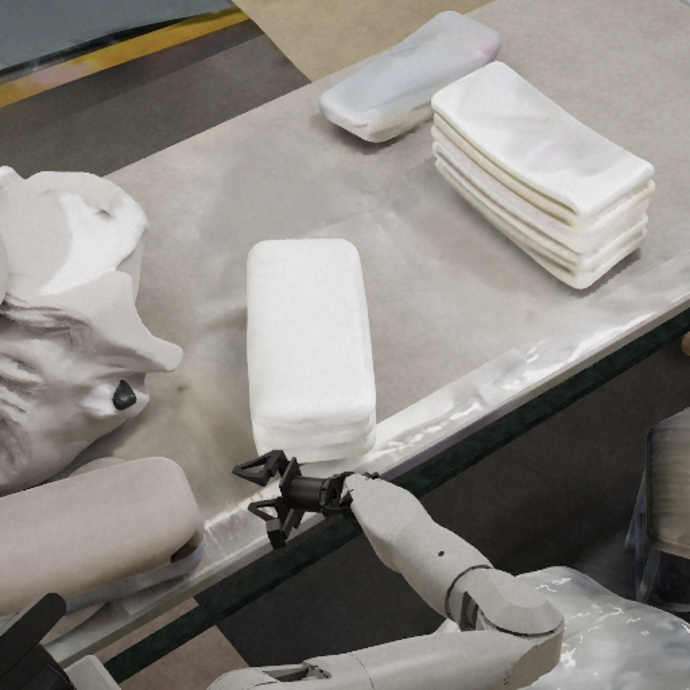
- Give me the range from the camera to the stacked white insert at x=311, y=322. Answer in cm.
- 268 cm
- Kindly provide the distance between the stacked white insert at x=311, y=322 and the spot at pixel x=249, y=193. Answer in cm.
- 59 cm
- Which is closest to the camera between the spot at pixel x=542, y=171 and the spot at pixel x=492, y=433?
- The spot at pixel x=542, y=171
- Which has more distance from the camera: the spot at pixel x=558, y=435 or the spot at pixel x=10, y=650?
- The spot at pixel x=558, y=435
